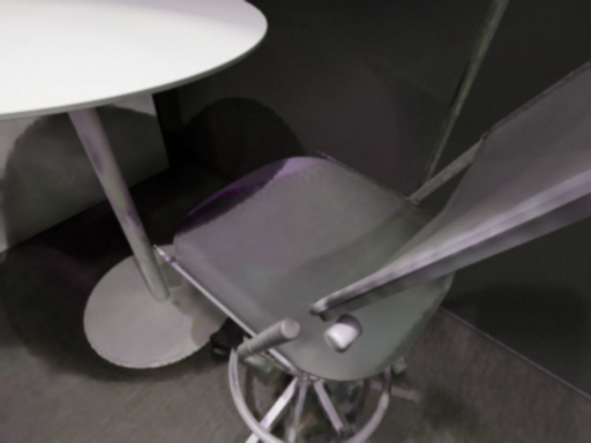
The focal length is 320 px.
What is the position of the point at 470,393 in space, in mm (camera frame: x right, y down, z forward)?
(645, 636, 1193)

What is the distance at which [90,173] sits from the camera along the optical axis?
1.678 meters

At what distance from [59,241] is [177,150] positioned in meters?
0.870

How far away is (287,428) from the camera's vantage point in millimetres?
1078

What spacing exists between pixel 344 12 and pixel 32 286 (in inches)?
64.54

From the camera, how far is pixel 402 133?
3.646ft

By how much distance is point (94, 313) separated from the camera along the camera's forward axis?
1313mm

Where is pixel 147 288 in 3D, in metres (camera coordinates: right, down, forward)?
(-0.645, 0.294, 1.408)

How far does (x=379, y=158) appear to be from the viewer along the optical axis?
122.4 cm

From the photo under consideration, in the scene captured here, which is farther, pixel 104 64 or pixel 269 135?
pixel 269 135

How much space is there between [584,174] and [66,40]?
0.724 meters

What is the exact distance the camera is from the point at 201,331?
128.6cm

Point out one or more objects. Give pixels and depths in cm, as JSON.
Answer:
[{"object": "chair", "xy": [285, 271], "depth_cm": 58.5}]

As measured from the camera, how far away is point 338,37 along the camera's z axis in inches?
42.28

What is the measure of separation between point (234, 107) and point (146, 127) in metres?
0.576

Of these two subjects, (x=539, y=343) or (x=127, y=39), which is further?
(x=539, y=343)

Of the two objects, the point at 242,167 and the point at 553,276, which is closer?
the point at 553,276

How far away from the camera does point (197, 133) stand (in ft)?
6.321
